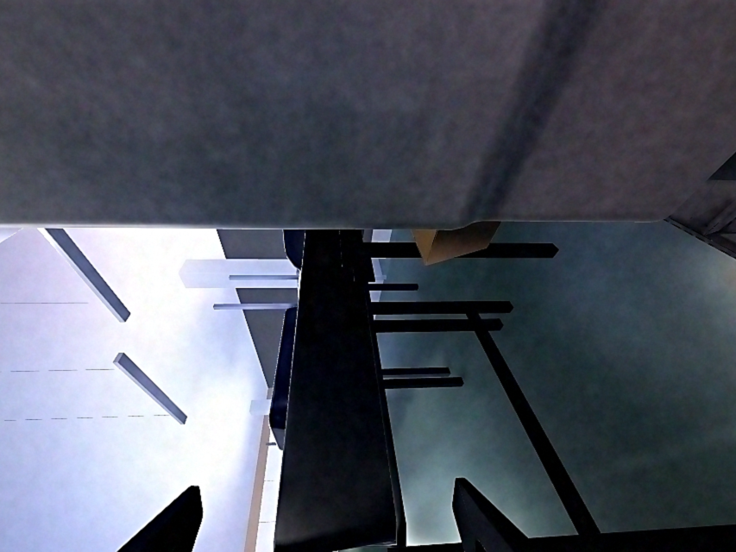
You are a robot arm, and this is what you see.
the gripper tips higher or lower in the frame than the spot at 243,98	lower
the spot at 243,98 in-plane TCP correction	left 30 millimeters, up 136 millimeters
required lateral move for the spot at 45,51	left
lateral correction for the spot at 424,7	right 30 millimeters
